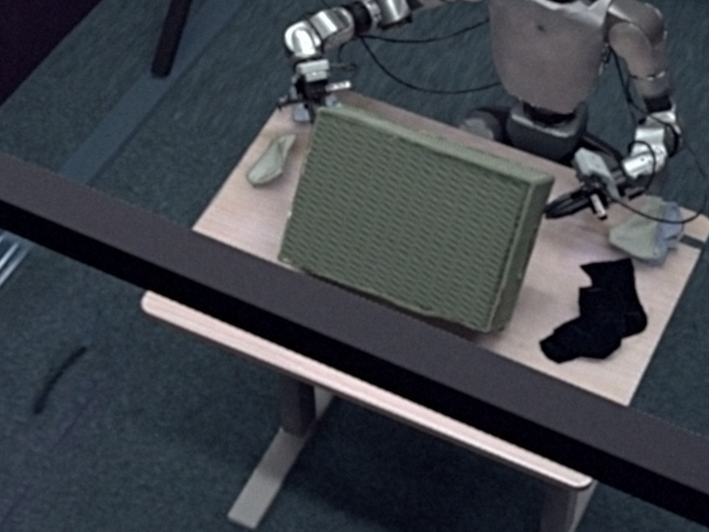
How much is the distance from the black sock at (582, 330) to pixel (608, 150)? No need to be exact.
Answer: About 0.5 m.
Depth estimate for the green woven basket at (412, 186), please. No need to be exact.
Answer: About 2.7 m.
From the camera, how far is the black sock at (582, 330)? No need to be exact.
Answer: About 2.8 m.
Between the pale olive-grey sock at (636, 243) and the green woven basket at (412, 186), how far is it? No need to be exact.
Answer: About 0.4 m.
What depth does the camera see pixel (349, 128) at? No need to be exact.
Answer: About 2.8 m.
